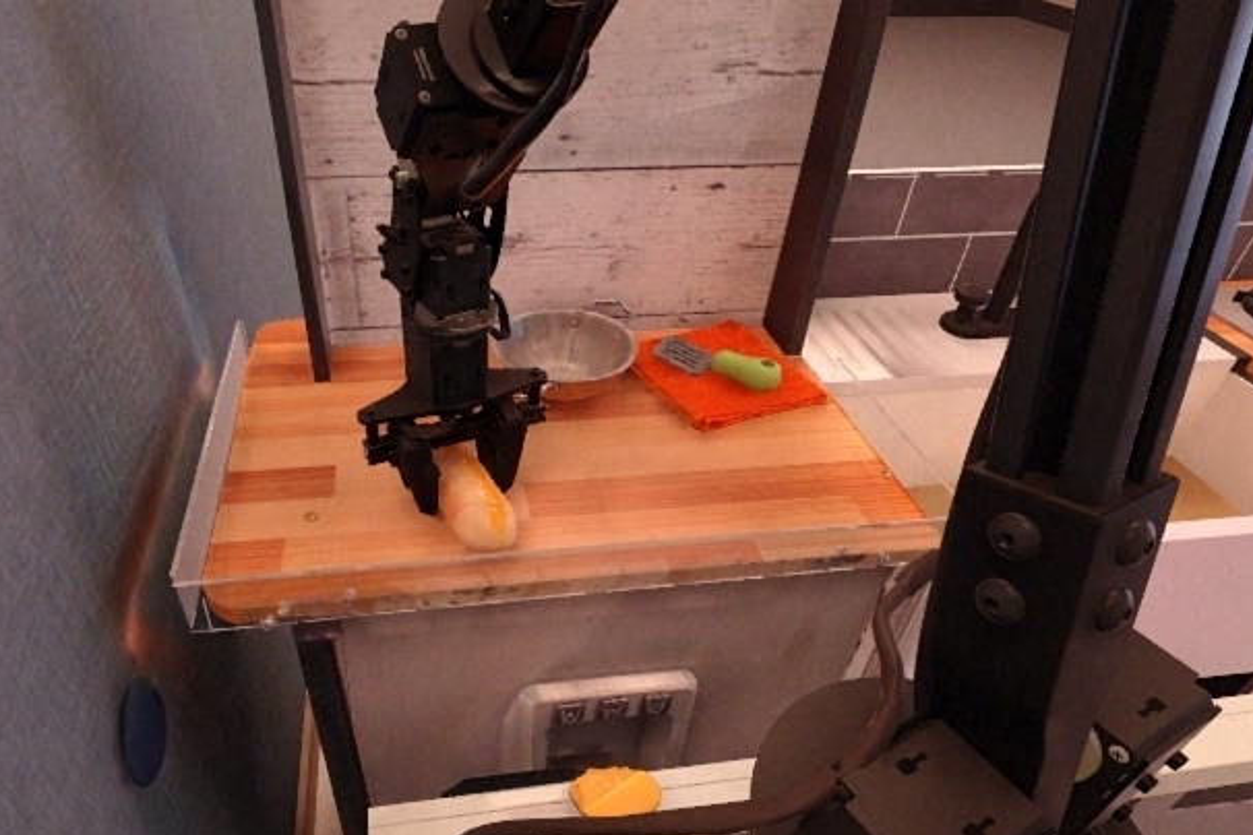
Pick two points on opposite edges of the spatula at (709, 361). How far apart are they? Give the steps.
True size: about 8.9 cm
Endpoints: (653, 348), (781, 379)
Size in the image = sqrt((781 - 653)^2 + (379 - 348)^2) = 132 px
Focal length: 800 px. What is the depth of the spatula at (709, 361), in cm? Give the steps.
Distance = focal length * true size / size in the image = 800 * 8.9 / 132 = 53.9 cm
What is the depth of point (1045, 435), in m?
0.140
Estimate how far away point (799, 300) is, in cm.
55.4
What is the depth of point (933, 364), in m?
0.573
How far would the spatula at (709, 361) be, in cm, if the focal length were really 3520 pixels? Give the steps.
Distance = focal length * true size / size in the image = 3520 * 8.9 / 132 = 237.3 cm
